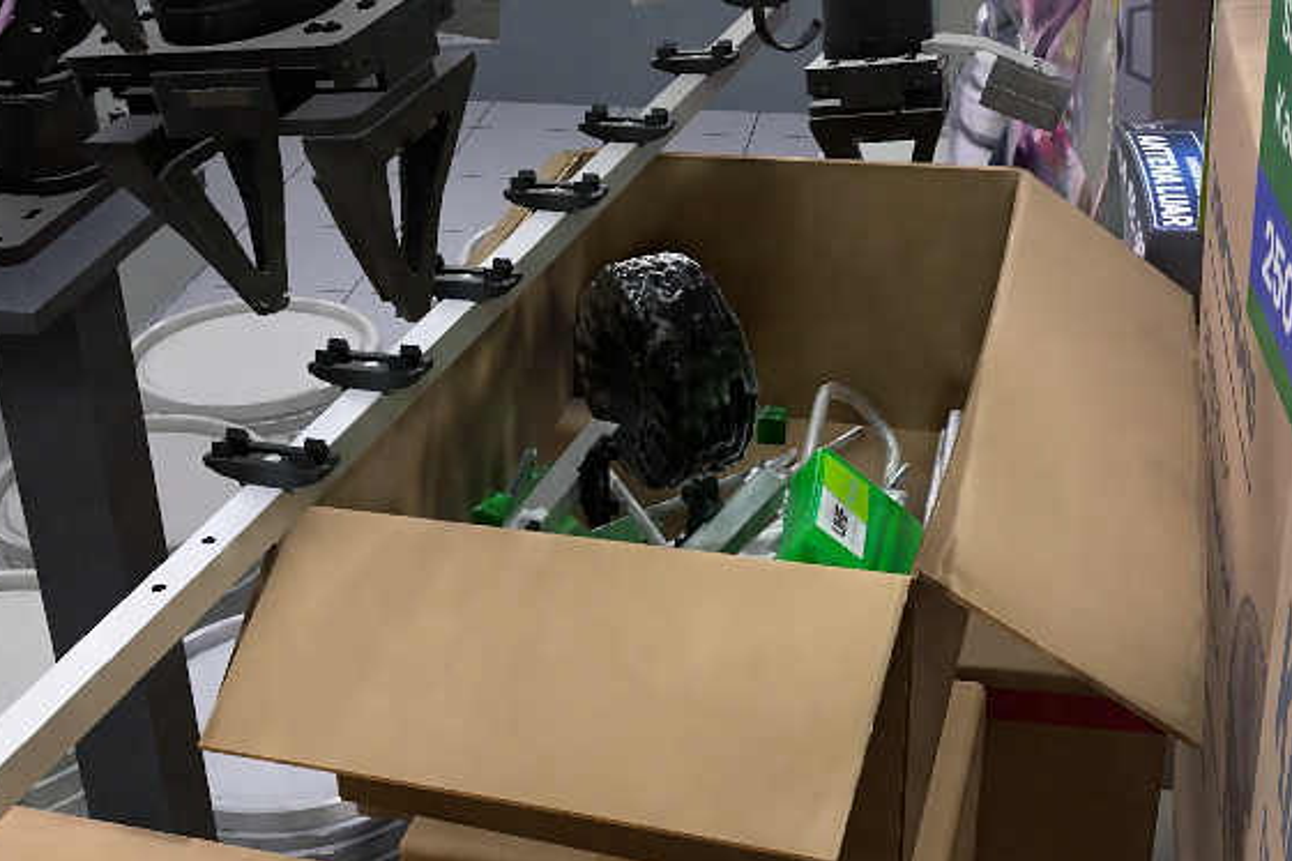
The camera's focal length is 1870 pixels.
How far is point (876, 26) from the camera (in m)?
0.932
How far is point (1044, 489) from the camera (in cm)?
64.5
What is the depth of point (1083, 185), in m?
1.304
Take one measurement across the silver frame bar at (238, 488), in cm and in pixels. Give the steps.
True size: about 3.7 cm
Endpoints: (205, 455), (284, 533)
Size in the image = sqrt((284 - 205)^2 + (533 - 455)^2) = 111 px
